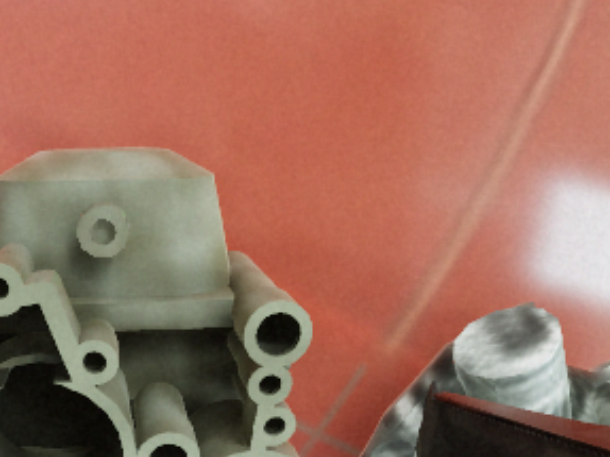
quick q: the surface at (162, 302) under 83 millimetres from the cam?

no

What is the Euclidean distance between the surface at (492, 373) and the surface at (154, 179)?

approximately 94 millimetres

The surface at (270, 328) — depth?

approximately 118 millimetres

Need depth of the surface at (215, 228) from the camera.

approximately 122 millimetres

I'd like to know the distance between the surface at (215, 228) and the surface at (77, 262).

approximately 30 millimetres

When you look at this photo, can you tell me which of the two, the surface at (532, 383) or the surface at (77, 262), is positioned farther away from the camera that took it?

the surface at (532, 383)

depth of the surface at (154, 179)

approximately 112 millimetres

